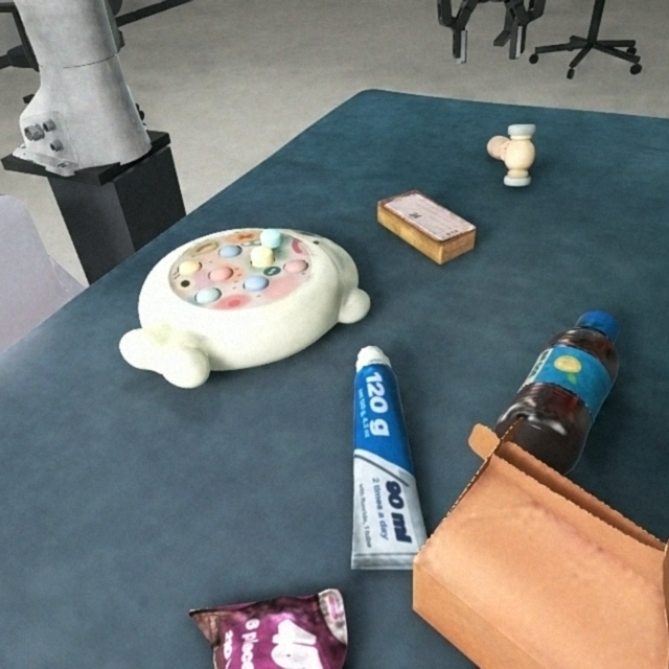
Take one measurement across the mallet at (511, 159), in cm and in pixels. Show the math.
Actual size ≈ 7.3 cm
Edges: (511, 125), (511, 185)
Size in the image = 185 − 125 = 60 px
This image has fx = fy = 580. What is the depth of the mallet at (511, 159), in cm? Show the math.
Distance from the camera = focal length × actual size / size in the image = 580 × 7.3 / 60 = 70.6 cm
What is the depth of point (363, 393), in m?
0.445
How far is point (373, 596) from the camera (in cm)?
35.0
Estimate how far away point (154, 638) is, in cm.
34.0
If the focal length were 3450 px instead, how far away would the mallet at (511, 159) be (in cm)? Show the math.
Distance from the camera = focal length × actual size / size in the image = 3450 × 7.3 / 60 = 419.8 cm
